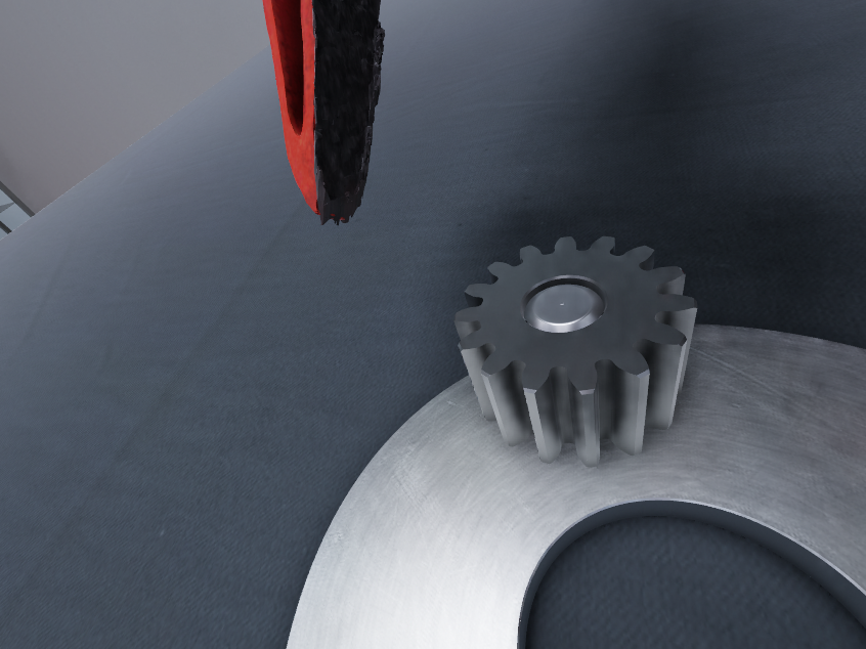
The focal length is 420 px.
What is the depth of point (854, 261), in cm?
10.3
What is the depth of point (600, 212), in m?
0.149
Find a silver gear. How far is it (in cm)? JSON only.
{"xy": [637, 363], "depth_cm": 6.6}
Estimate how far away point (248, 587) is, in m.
0.100
